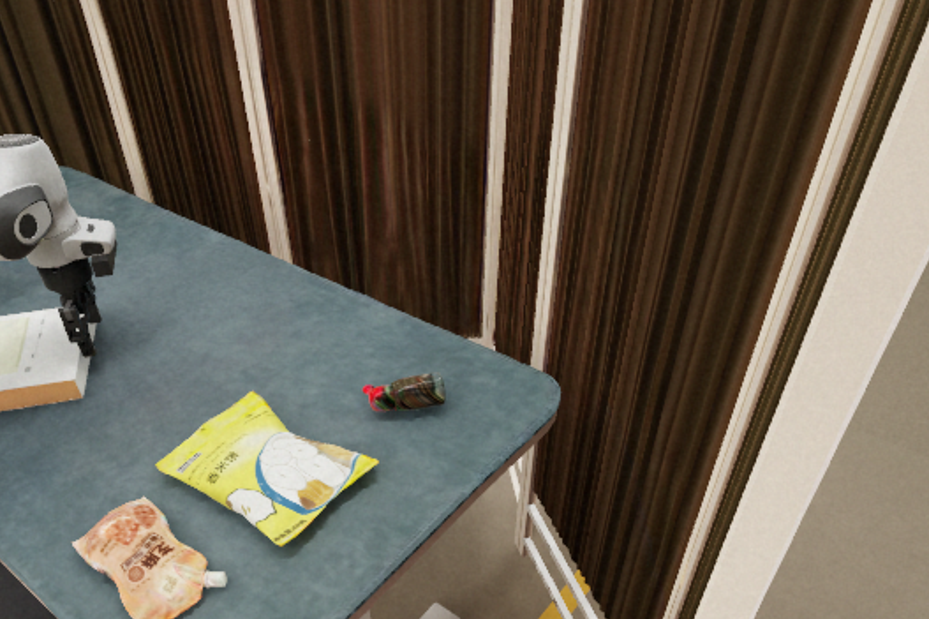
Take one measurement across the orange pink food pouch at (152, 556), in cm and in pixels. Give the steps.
True size ~ 8.9 cm
Endpoints: (117, 586), (176, 537)
Apparent size = sqrt((176 - 117)**2 + (586 - 537)**2) = 77 px
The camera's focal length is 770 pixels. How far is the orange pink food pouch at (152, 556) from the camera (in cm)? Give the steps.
Depth = focal length * true size / apparent size = 770 * 8.9 / 77 = 89.0 cm
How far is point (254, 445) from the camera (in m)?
1.022
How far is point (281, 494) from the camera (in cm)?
96.1
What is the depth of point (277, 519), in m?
0.945
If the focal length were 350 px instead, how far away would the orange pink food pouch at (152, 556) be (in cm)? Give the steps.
Depth = focal length * true size / apparent size = 350 * 8.9 / 77 = 40.5 cm
